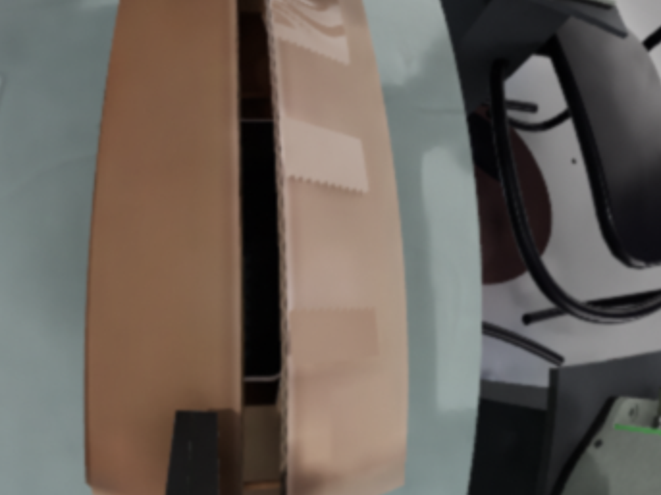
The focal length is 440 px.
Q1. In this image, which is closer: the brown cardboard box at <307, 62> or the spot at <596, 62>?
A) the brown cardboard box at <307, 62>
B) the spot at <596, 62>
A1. A) the brown cardboard box at <307, 62>

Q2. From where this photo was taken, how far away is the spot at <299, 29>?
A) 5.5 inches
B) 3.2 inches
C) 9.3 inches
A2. A) 5.5 inches

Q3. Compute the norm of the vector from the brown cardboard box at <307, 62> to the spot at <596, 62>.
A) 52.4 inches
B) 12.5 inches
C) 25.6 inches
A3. C) 25.6 inches

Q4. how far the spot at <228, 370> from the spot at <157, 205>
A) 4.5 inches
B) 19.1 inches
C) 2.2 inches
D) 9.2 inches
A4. C) 2.2 inches

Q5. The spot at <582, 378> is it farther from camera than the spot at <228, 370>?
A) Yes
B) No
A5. A) Yes

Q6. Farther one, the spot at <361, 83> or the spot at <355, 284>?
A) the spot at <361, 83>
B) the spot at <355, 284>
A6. A) the spot at <361, 83>

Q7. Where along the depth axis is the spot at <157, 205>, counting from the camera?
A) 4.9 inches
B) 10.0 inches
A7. A) 4.9 inches

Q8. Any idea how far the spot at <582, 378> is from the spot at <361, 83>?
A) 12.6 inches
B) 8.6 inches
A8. A) 12.6 inches

